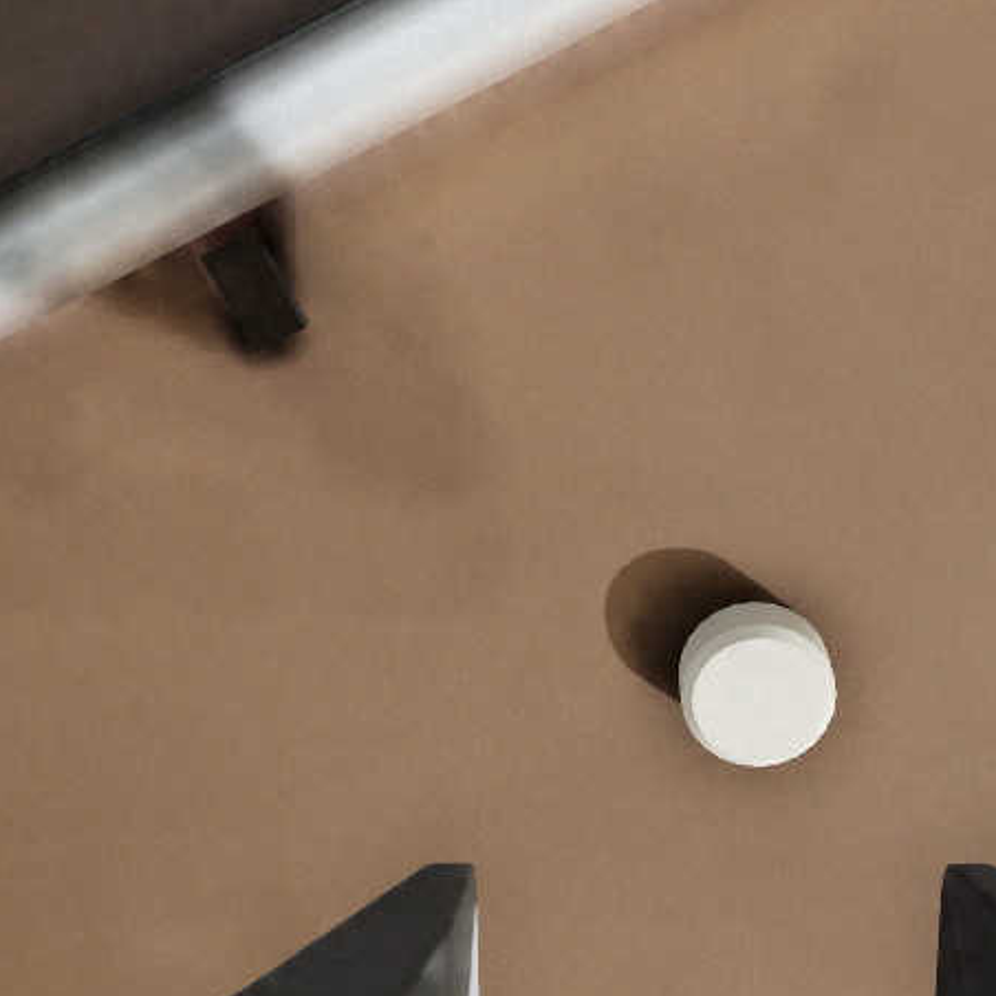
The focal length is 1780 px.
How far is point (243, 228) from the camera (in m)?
0.129
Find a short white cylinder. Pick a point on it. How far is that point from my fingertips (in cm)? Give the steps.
Where the fingertips would meet: pixel (707, 962), depth ≈ 10.4 cm
Short white cylinder: pixel (748, 712), depth ≈ 13.2 cm
Forward = object depth − fingertip depth = 13.2 − 10.4 = 2.8 cm
Right of the fingertips ≈ 0.5 cm
Down from the fingertips ≈ -0.9 cm
Total distance = √(forward² + right² + down²) = √(2.8² + 0.5² + (-0.9)²) = 3.0 cm
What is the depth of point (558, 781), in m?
0.140
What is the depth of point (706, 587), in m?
0.136
